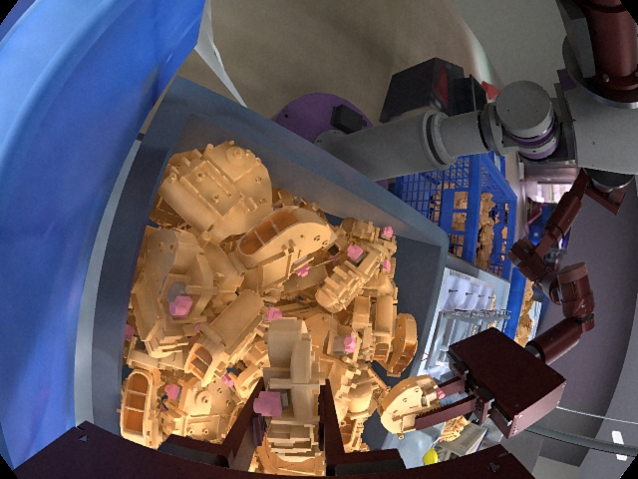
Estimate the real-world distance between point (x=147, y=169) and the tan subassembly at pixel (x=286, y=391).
~15.2 centimetres

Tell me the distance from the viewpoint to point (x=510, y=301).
~104.9 centimetres

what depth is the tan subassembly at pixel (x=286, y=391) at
~10.7 centimetres

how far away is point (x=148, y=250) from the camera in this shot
~15.1 centimetres

